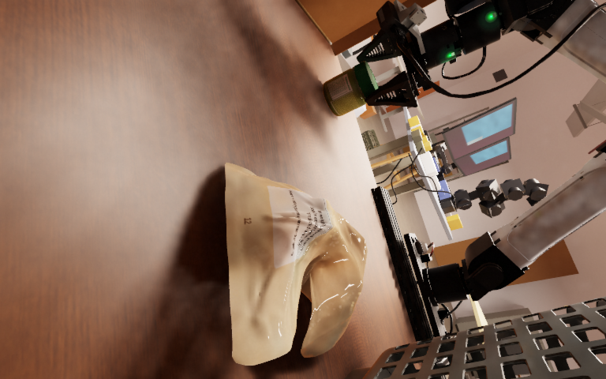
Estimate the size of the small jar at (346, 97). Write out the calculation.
Physical span: about 6.5 cm
Endpoints: (336, 75), (352, 110)
Span in the image = sqrt((352 - 336)^2 + (110 - 75)^2) = 38 px
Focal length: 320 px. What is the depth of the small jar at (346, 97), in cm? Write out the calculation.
Distance = focal length * physical span / span in the image = 320 * 6.5 / 38 = 54.7 cm
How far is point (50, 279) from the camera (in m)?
0.129
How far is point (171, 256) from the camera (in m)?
0.181
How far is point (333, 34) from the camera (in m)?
0.714
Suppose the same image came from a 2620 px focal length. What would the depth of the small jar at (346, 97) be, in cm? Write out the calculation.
Distance = focal length * physical span / span in the image = 2620 * 6.5 / 38 = 448.2 cm
